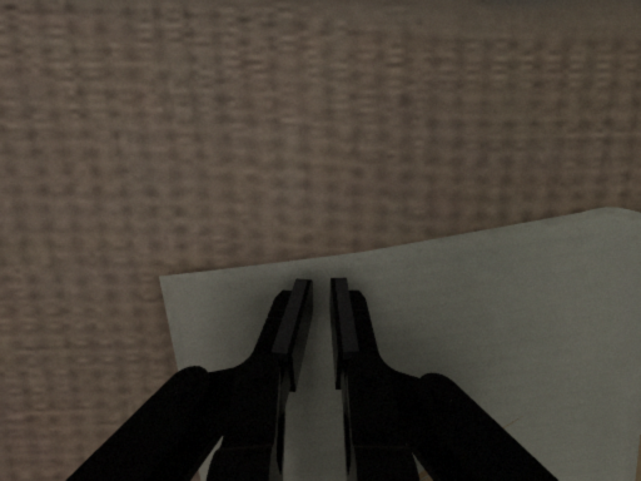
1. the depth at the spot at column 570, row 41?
0.110 meters.
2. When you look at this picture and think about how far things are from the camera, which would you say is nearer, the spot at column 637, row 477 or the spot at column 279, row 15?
The spot at column 279, row 15.
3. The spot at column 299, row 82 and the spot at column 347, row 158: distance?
0.038 meters.
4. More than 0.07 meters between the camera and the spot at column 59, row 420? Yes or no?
Yes.
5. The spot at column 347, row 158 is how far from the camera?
0.114 meters.
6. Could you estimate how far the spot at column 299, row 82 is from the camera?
0.109 meters.
